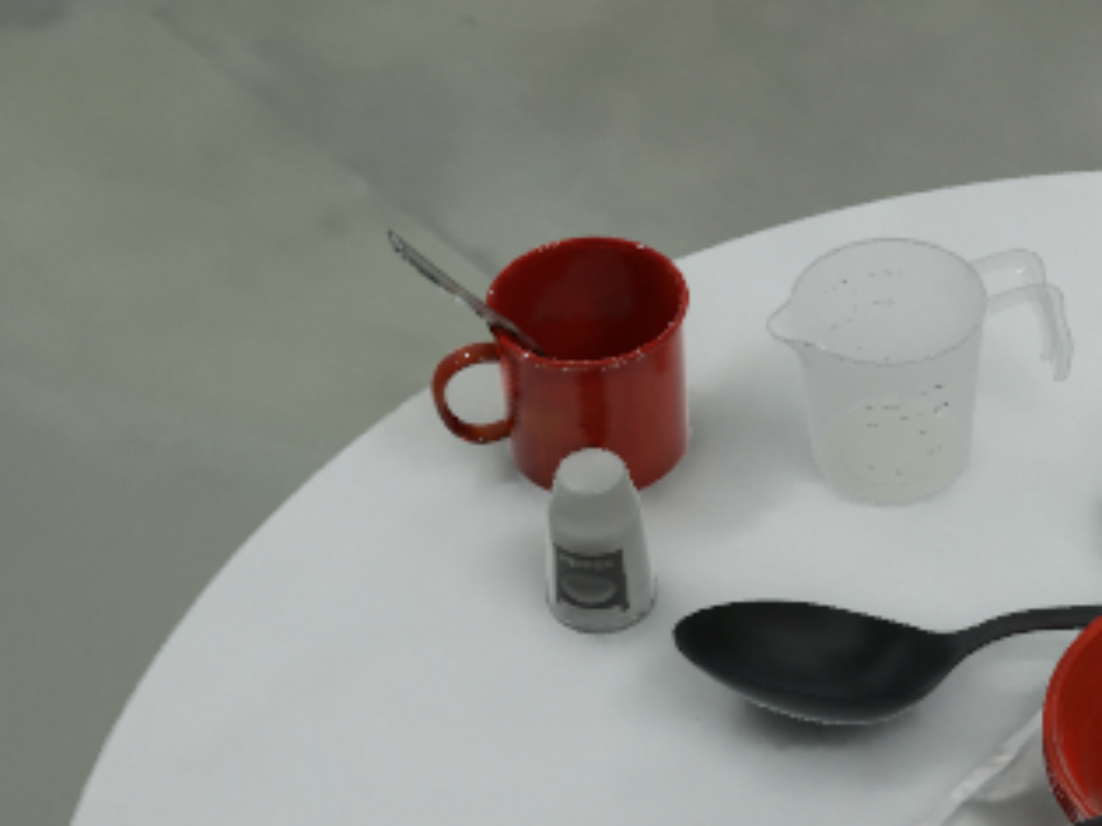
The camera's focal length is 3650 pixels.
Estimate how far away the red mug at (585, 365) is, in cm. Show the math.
True size ≈ 10.4 cm
Endpoints: (437, 365), (685, 365)
Apparent size = 685 − 437 = 248 px
Distance from the camera = focal length × true size ÷ apparent size = 3650 × 10.4 ÷ 248 = 153.1 cm
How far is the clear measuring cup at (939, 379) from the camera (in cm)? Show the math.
True size ≈ 10.0 cm
Endpoints: (889, 238), (968, 460)
Apparent size = √((968 − 889)² + (460 − 238)²) = 236 px
Distance from the camera = focal length × true size ÷ apparent size = 3650 × 10.0 ÷ 236 = 154.7 cm
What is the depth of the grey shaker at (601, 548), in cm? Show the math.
True size ≈ 7.8 cm
Endpoints: (601, 448), (601, 632)
Apparent size = 632 − 448 = 184 px
Distance from the camera = focal length × true size ÷ apparent size = 3650 × 7.8 ÷ 184 = 154.7 cm
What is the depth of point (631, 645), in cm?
148.7
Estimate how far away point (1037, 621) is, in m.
1.445
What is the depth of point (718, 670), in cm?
143.9
